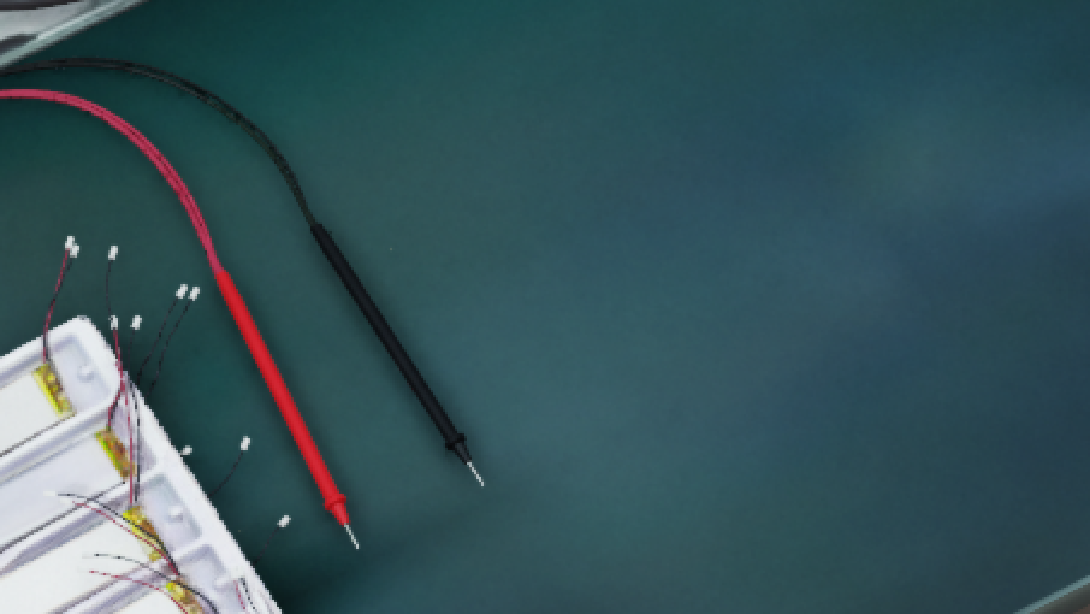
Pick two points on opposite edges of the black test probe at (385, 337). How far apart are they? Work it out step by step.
Physical span: about 12.6 cm
Endpoints: (312, 229), (483, 482)
Apparent span = sqrt((483 - 312)^2 + (482 - 229)^2) = 305 px
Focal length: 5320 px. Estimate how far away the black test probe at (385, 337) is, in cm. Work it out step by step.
Distance from the camera = focal length * physical span / apparent span = 5320 * 12.6 / 305 = 219.8 cm
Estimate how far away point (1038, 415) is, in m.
2.060
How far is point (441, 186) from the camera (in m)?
2.099
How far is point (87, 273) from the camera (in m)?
2.084
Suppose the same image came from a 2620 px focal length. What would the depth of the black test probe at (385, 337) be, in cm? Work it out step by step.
Distance from the camera = focal length * physical span / apparent span = 2620 * 12.6 / 305 = 108.2 cm
